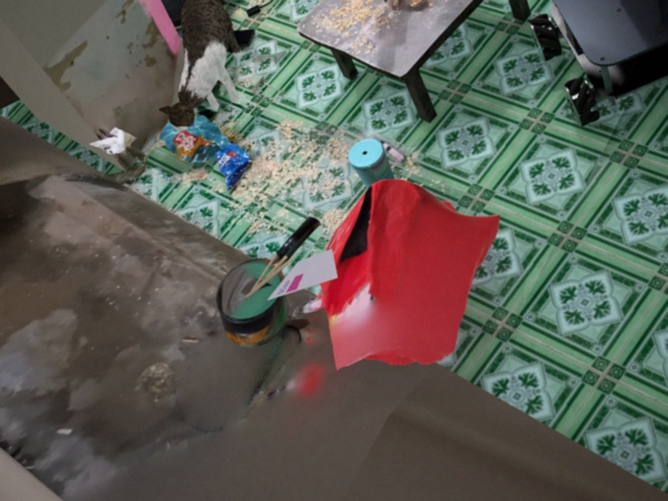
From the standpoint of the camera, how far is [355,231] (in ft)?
10.220

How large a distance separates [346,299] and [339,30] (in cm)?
99.9

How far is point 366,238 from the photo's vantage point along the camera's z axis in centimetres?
304.8

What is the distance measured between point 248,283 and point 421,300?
1.822 feet

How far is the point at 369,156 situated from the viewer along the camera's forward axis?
327.8 centimetres

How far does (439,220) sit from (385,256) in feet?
0.632

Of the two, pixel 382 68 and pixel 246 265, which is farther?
pixel 382 68

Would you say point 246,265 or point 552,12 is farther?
point 552,12

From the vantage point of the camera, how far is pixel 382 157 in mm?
3268

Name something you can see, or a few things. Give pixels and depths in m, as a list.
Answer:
- blue snack bag (237,163): 3.735 m
- green container (242,284): 3.217 m
- red plastic bag (399,292): 2.959 m
- low grey work table (374,46): 3.436 m

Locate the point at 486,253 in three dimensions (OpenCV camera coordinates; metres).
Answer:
(0.428, 0.009, 3.115)

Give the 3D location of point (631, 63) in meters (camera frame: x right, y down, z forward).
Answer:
(0.869, -0.547, 3.240)

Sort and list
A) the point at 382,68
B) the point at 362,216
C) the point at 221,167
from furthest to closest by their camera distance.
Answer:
the point at 221,167 → the point at 382,68 → the point at 362,216

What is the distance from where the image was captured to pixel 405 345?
114.41 inches

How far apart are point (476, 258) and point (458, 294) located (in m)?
0.122

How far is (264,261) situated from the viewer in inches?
122.88

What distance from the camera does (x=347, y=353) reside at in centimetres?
292.8

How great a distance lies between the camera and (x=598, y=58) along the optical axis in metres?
3.112
